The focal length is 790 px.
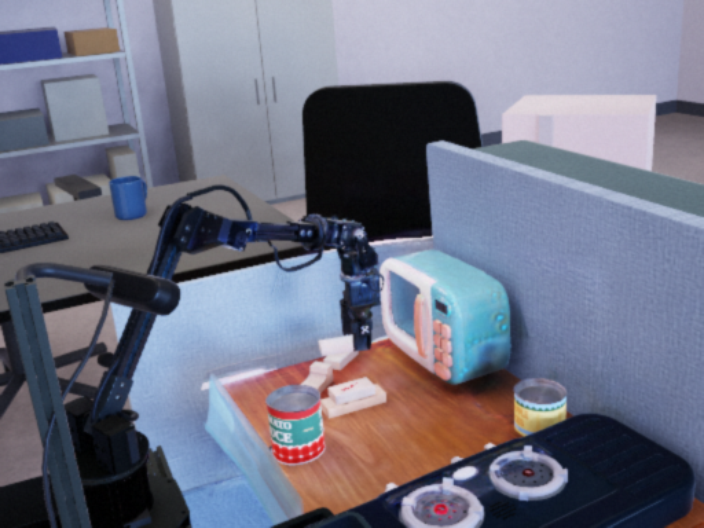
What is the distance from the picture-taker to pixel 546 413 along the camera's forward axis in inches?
39.31

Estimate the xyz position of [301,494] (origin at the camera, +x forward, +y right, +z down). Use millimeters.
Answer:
(949, -60, 275)

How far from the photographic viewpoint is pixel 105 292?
0.65 metres

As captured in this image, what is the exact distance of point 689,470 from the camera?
87.0 centimetres

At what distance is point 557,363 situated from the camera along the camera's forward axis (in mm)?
1082

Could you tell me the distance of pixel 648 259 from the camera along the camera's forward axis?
2.904ft

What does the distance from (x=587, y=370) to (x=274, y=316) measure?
0.58 metres

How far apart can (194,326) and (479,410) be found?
1.706 ft

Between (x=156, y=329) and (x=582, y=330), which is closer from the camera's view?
(x=582, y=330)

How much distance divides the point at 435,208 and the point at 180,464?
2.047 ft

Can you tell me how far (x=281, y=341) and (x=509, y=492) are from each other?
643 mm

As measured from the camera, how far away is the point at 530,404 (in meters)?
1.00

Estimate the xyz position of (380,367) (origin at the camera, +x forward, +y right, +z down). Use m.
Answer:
(1.233, 0.044, 0.161)

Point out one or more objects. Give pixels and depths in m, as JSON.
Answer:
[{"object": "desk mug", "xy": [135, 194], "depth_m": 1.977}, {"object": "keyboard", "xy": [44, 238], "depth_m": 1.855}, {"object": "rectangular block", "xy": [338, 343], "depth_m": 1.256}]

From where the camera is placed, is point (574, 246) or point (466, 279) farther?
point (466, 279)

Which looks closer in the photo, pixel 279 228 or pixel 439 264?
pixel 279 228

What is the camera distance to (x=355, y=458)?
1.01 m

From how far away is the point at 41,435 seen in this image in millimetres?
575
